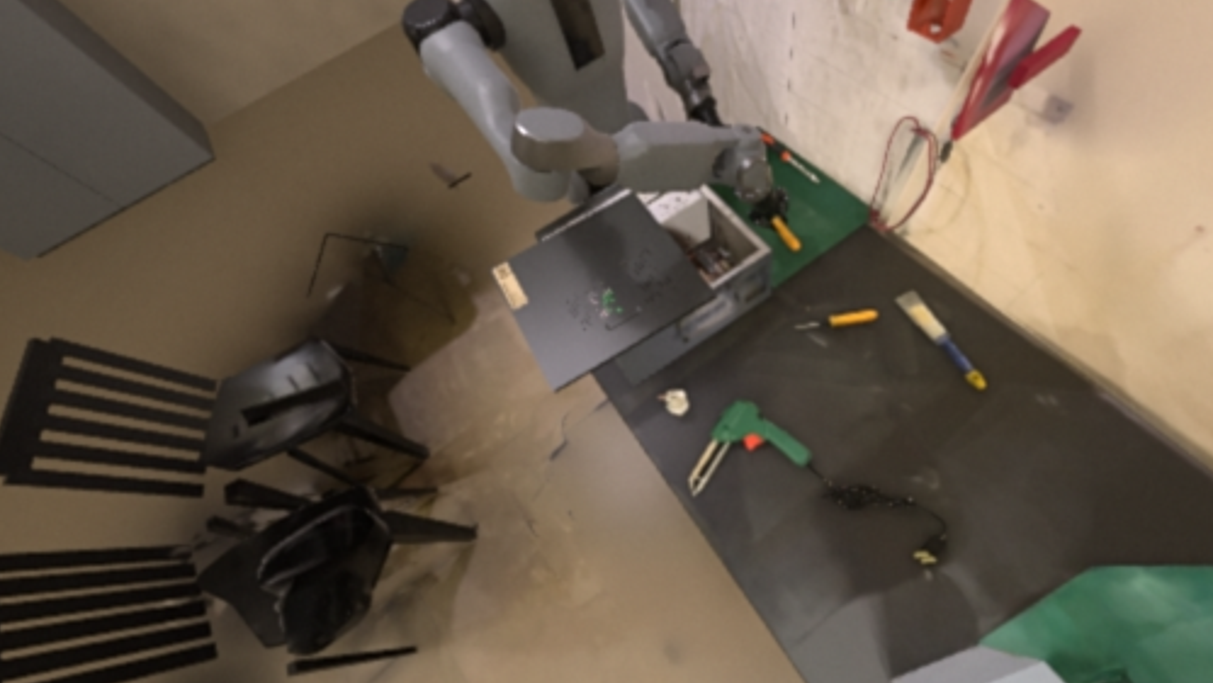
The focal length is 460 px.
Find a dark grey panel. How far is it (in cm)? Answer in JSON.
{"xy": [533, 300], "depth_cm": 94.9}
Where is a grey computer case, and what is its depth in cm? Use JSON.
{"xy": [747, 283], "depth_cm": 95.8}
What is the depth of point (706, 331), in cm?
101.0
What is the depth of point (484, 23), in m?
0.796
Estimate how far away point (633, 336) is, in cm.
88.2
